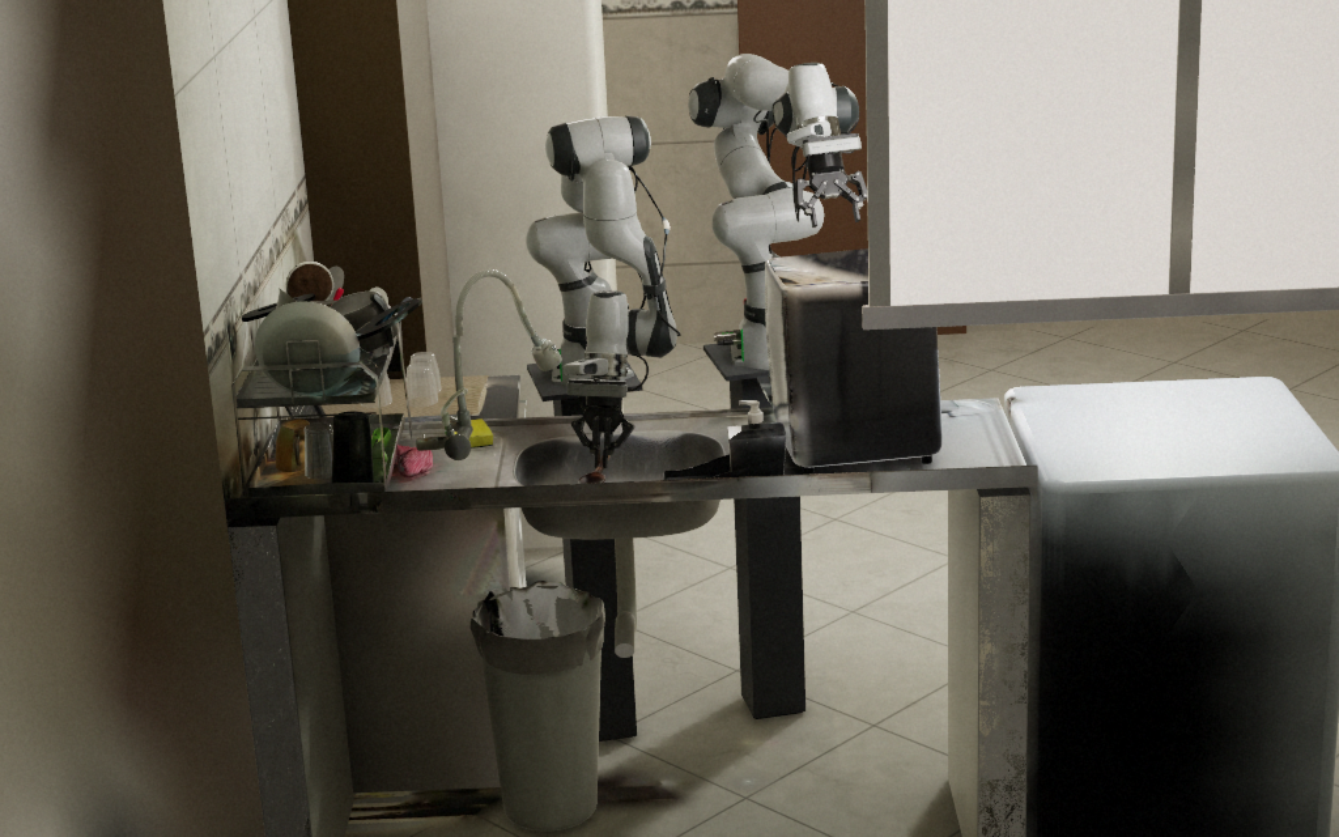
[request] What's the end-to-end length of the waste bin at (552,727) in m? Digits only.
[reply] 0.55
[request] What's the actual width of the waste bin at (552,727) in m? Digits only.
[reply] 0.24
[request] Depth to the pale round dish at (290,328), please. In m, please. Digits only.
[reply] 4.15
